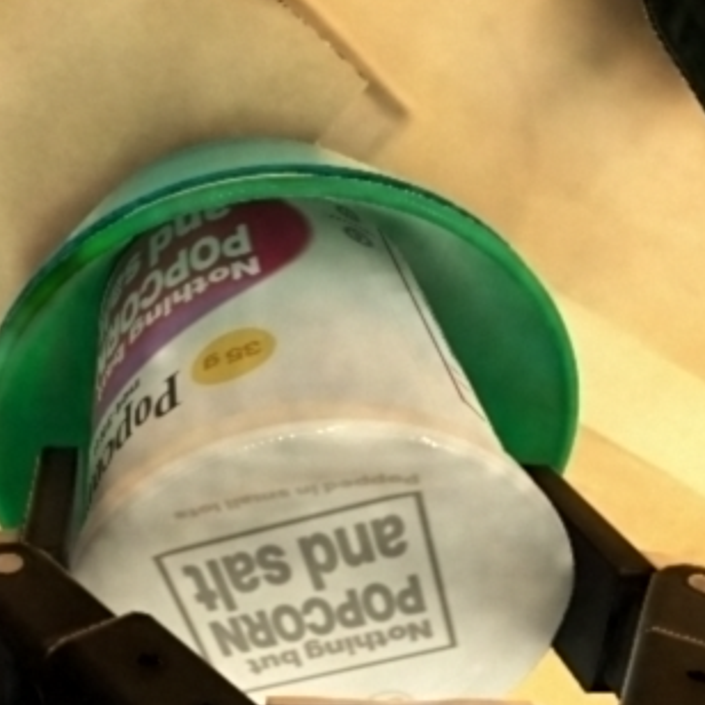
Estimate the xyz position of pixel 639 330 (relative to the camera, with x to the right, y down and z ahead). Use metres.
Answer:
(0.070, -0.005, 0.252)

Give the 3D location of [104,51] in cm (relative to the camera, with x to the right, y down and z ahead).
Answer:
(-5.3, -6.3, 18.2)

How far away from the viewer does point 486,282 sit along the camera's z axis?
0.587 feet

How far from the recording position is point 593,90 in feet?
0.699

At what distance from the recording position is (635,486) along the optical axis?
283 millimetres

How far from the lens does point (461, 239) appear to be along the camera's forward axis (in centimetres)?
16.0

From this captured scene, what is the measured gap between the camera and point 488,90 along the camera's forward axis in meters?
0.208

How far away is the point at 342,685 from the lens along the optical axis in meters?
0.153

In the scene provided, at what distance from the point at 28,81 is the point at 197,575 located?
113 mm

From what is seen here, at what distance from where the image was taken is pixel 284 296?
15.2 centimetres

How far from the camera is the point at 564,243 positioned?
0.764ft

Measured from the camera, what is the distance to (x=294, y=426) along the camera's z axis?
119mm

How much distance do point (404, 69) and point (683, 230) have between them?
82 mm

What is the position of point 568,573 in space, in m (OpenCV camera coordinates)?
(0.031, 0.033, 0.143)
